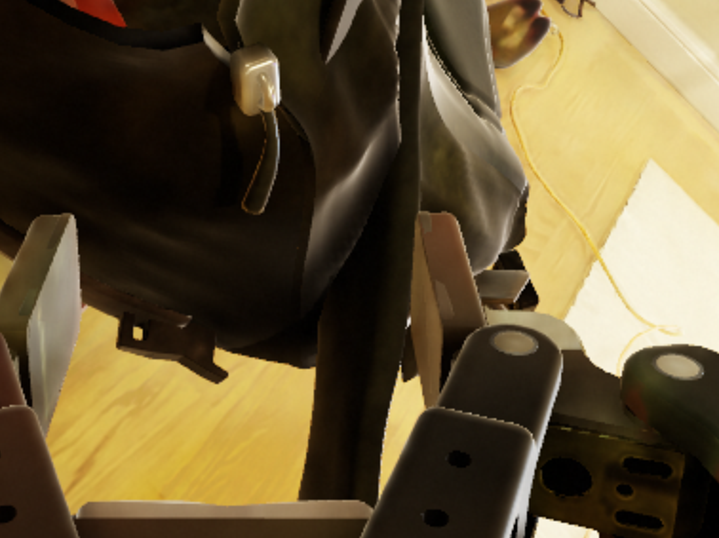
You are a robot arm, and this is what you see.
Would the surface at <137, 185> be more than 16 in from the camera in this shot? No
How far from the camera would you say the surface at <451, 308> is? 5.7 in
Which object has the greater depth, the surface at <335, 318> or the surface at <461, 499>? The surface at <335, 318>
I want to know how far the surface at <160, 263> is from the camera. 10.3 in
